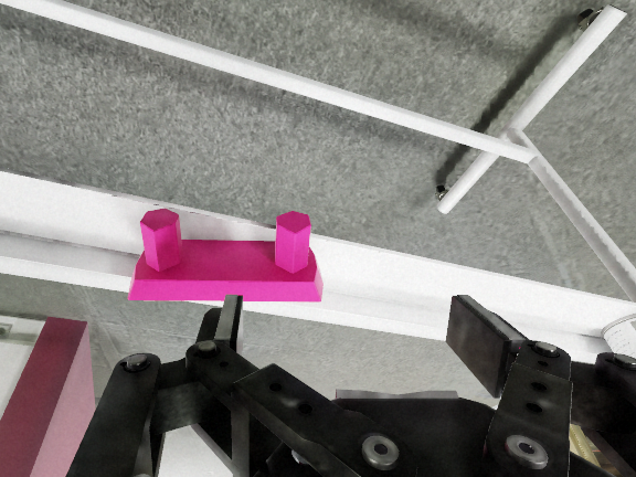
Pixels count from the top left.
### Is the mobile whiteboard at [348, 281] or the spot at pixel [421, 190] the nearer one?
the mobile whiteboard at [348, 281]

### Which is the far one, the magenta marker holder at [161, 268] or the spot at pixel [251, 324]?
the spot at pixel [251, 324]

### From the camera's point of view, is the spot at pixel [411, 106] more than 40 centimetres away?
yes

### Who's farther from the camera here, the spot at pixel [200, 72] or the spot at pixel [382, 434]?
the spot at pixel [200, 72]

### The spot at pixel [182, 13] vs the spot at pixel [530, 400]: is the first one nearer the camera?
no

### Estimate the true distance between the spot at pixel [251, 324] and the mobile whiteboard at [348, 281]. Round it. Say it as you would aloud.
one hundred forty-four centimetres

